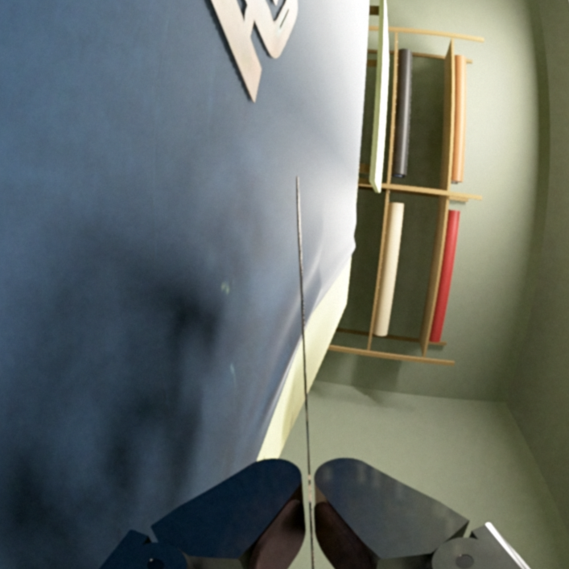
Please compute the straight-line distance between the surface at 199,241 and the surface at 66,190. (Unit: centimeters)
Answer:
Looks like 7.5 centimeters.
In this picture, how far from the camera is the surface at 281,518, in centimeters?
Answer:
8.7 centimeters.
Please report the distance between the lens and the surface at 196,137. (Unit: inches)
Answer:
Roughly 5.1 inches.
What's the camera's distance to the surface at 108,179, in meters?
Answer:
Looks like 0.089 meters.
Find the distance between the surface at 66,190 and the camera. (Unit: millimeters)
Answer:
I'd estimate 75 millimeters.
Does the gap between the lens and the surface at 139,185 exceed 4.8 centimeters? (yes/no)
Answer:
yes
